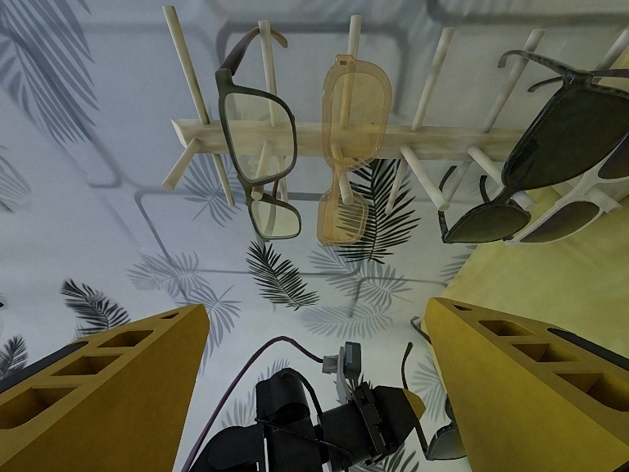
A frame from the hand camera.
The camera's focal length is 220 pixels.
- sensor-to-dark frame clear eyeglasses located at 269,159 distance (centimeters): 13
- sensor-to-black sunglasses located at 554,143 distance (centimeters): 13
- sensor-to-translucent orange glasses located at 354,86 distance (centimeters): 13
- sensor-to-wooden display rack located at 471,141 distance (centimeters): 20
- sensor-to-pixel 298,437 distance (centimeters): 25
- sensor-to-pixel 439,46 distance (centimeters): 16
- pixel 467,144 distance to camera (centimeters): 20
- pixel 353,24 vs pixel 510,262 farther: pixel 510,262
